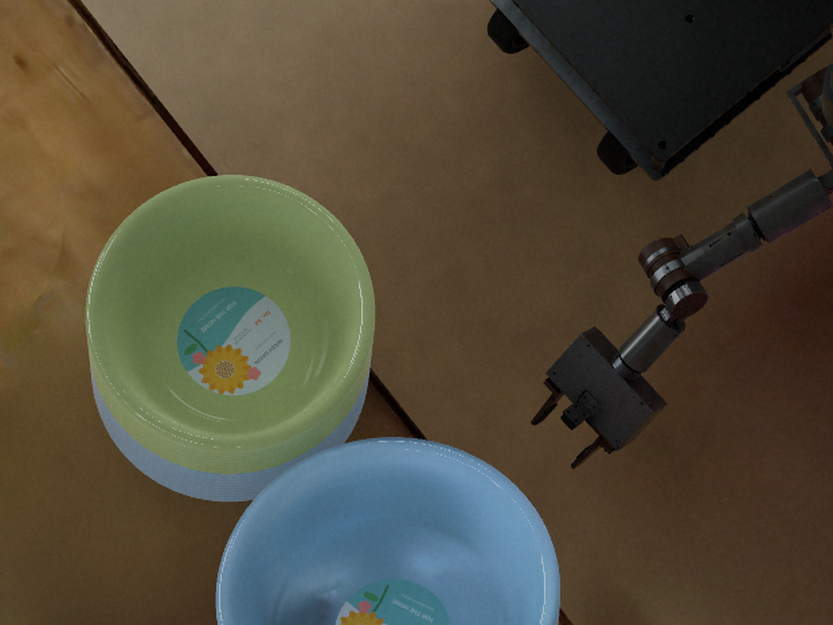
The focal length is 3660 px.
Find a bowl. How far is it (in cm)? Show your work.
Pixel: (219, 266)
Edge pixels: (85, 314), (374, 314)
Size in pixels = 374 − 85 = 289 px
Actual size ≈ 34.6 cm
Depth = focal length × actual size / size in pixels = 3660 × 34.6 / 289 = 438.2 cm
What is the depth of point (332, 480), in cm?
442.8
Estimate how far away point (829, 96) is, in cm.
462.7
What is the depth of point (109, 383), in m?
4.364
